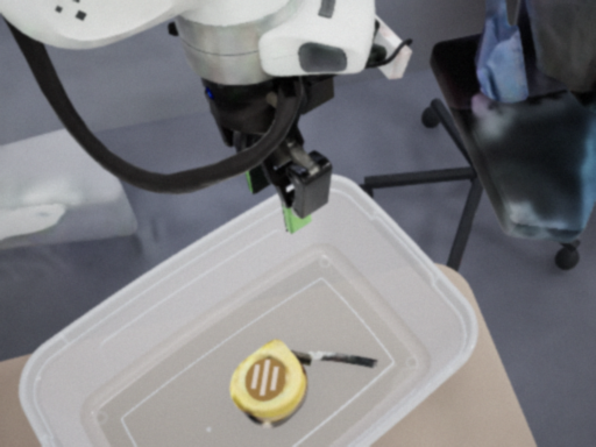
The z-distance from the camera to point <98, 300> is 1.63 m.
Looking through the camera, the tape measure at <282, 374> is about 0.58 m away.
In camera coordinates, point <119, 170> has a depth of 0.49 m.
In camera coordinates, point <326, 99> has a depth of 0.52 m.
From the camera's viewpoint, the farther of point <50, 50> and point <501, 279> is point <50, 50>.
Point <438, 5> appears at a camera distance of 2.11 m.
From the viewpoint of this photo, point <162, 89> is 1.95 m away.
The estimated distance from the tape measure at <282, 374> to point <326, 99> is 0.23 m.
